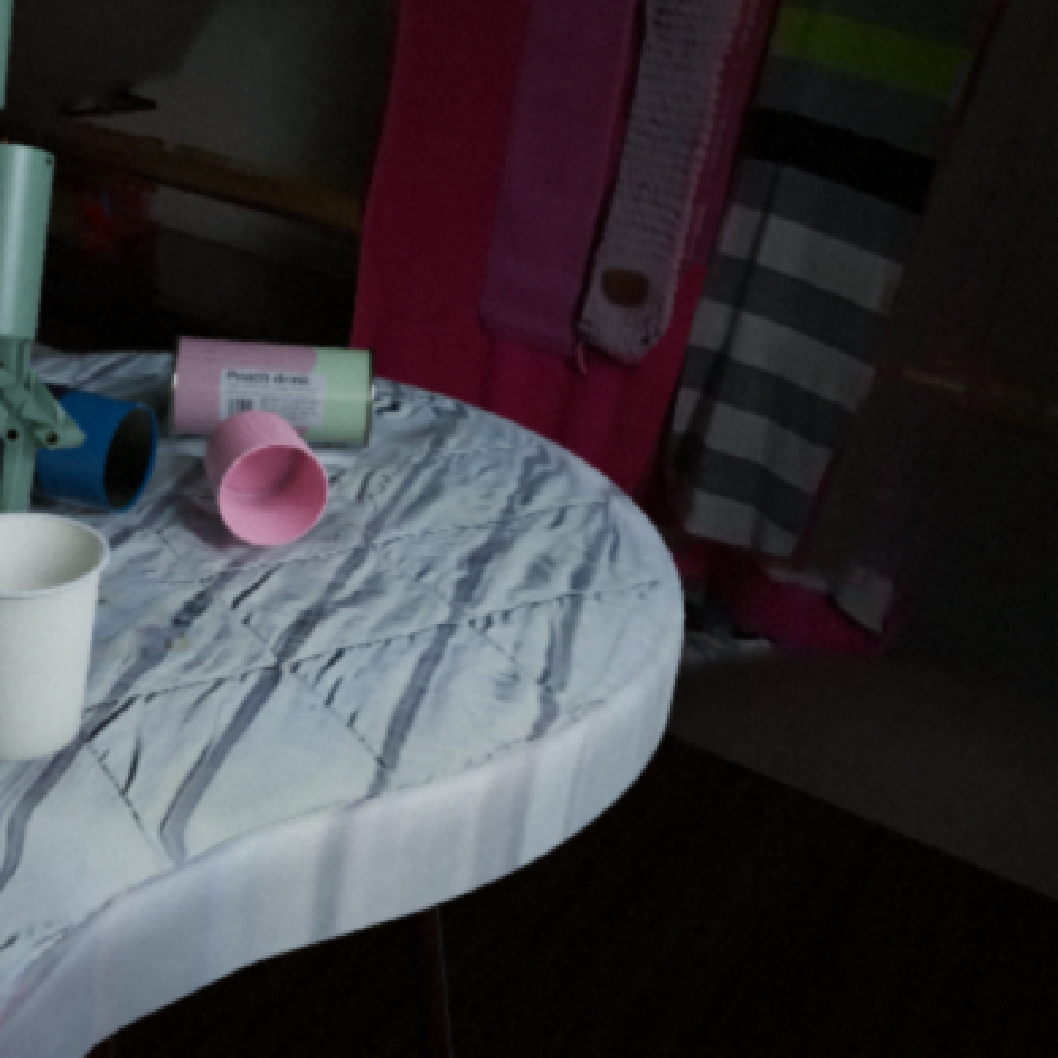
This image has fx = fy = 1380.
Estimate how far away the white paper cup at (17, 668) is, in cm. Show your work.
True span ≈ 10.4 cm
Edge pixels: (17, 513), (17, 762)
Span in pixels = 762 - 513 = 249 px
Distance from the camera = focal length * true span / span in pixels = 1380 * 10.4 / 249 = 57.6 cm
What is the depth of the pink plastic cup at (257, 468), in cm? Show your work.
True span ≈ 8.0 cm
Edge pixels: (225, 420), (301, 534)
Span in pixels = sqrt((301 - 225)^2 + (534 - 420)^2) = 137 px
Distance from the camera = focal length * true span / span in pixels = 1380 * 8.0 / 137 = 80.6 cm
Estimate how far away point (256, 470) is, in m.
0.825
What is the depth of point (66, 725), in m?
0.579
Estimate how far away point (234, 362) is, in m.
0.878
